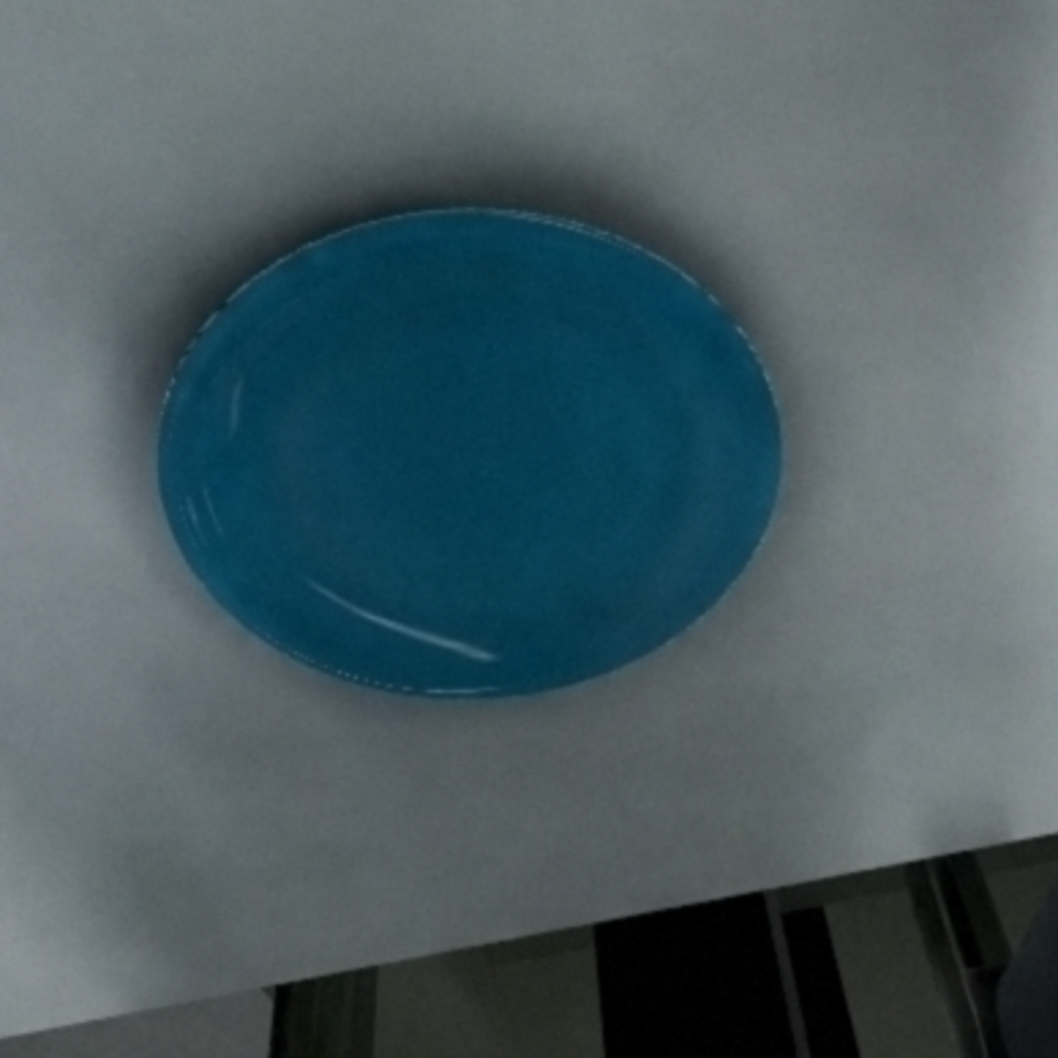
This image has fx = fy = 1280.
The breadth of the blue plate located at (355, 448) is about 9.7 cm.
